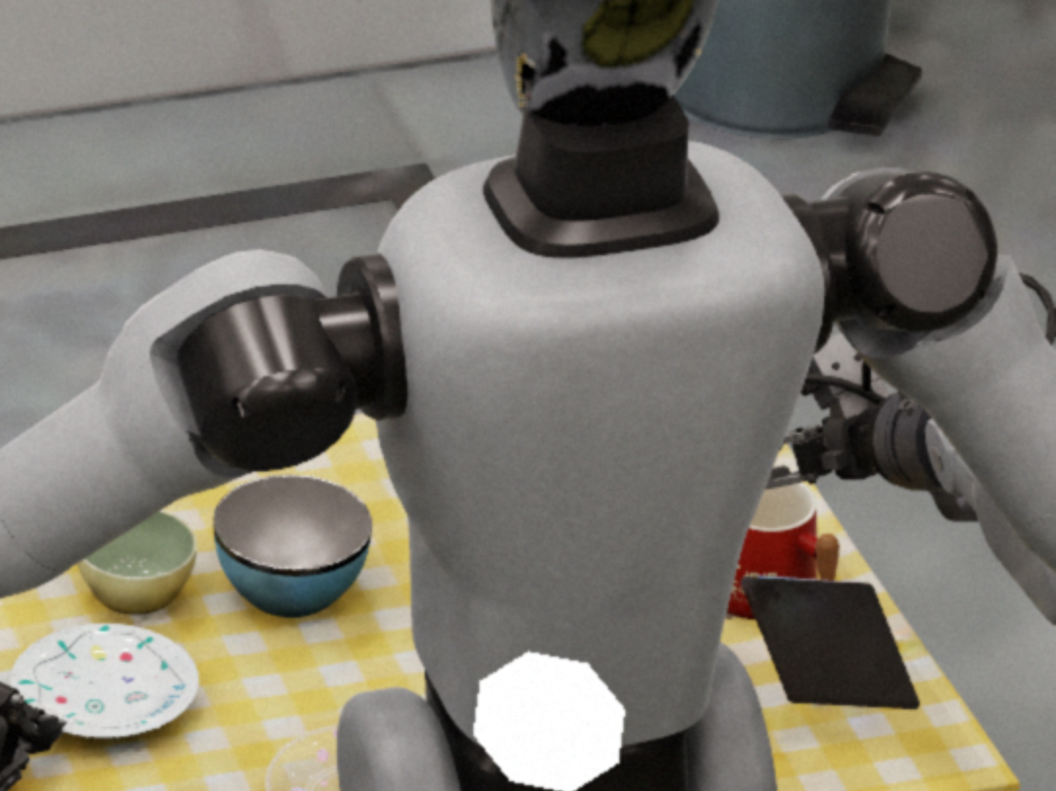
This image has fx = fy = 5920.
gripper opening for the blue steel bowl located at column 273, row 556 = 0.1 m
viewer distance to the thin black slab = 4.4 m
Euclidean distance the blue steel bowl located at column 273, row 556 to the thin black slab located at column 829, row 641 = 0.5 m
